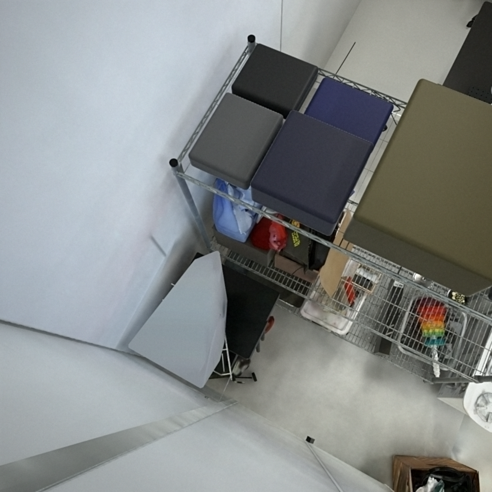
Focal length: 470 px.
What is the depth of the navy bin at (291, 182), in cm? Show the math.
True size ≈ 28.6 cm
Opposite edges: (287, 217), (330, 125)
Size in the image = sqrt((330 - 287)^2 + (217 - 125)^2) = 102 px
Depth = focal length * true size / size in the image = 470 * 28.6 / 102 = 131.8 cm
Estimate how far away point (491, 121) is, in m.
1.223
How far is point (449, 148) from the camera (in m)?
1.205
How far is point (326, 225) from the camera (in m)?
1.273
